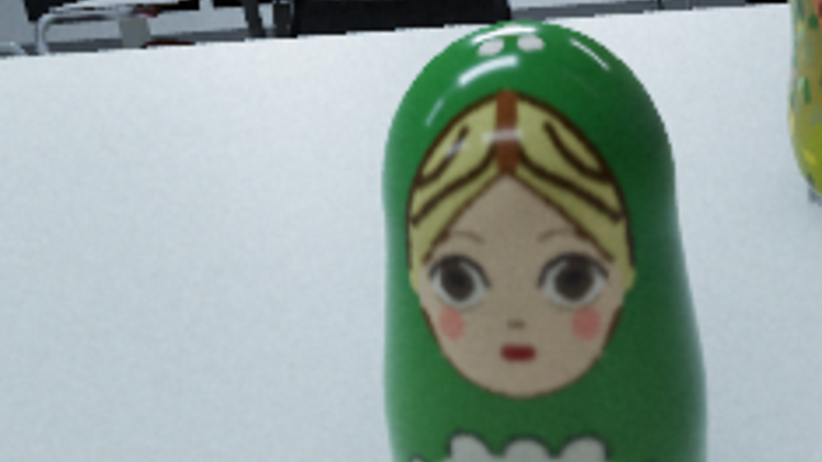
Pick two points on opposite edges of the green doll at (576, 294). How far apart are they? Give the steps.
Actual size ≈ 2.6 cm
Edge pixels: (384, 294), (691, 294)
Size in pixels = 691 − 384 = 307 px
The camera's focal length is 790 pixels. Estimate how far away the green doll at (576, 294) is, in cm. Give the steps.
Depth = focal length × actual size / size in pixels = 790 × 2.6 / 307 = 6.7 cm
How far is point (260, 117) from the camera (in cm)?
30.3
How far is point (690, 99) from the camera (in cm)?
27.2
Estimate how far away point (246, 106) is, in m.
0.320
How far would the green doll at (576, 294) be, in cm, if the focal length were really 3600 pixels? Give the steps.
Depth = focal length × actual size / size in pixels = 3600 × 2.6 / 307 = 30.5 cm
